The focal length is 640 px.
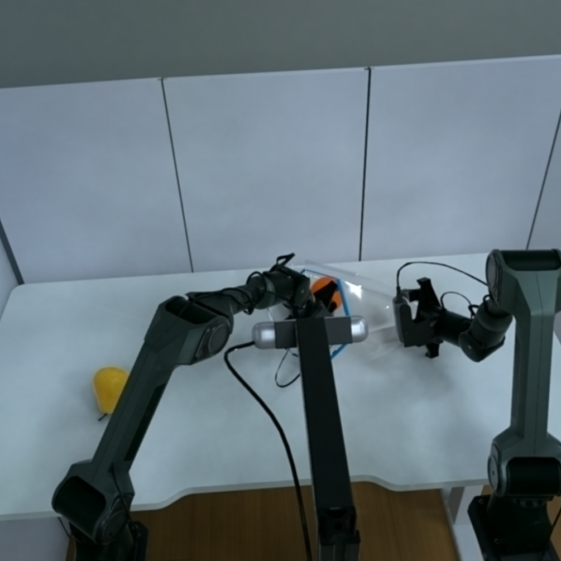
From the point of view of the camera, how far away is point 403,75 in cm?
124.7

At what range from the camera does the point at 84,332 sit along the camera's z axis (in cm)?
139.3

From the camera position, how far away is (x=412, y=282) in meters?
1.47

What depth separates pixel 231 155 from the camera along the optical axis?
134.5 centimetres

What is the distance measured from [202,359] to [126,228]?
65.0 centimetres

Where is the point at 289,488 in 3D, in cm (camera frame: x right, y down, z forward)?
(2.7, 62.0, 191.1)

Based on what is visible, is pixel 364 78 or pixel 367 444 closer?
pixel 367 444

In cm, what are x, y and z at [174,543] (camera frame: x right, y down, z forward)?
(-29.8, 73.9, 179.6)

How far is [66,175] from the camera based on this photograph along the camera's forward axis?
135.5cm

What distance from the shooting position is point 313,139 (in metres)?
1.33

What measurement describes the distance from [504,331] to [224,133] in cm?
67.1

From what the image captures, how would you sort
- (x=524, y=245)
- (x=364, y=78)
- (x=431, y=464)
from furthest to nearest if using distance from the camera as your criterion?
(x=524, y=245) > (x=364, y=78) > (x=431, y=464)

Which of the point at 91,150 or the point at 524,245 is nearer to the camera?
the point at 91,150

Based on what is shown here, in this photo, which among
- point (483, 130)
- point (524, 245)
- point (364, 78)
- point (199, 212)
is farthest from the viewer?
point (524, 245)

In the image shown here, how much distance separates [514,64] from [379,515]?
1256mm

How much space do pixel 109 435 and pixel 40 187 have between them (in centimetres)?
70.7

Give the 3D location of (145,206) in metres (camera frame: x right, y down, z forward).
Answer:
(-0.299, -0.164, 1.421)

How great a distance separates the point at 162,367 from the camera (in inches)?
34.18

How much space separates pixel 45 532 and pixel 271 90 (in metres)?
1.23

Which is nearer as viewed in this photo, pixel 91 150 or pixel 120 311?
pixel 91 150

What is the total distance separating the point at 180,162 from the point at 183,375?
447mm

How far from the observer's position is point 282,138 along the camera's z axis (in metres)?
1.32

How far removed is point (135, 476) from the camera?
3.680 ft
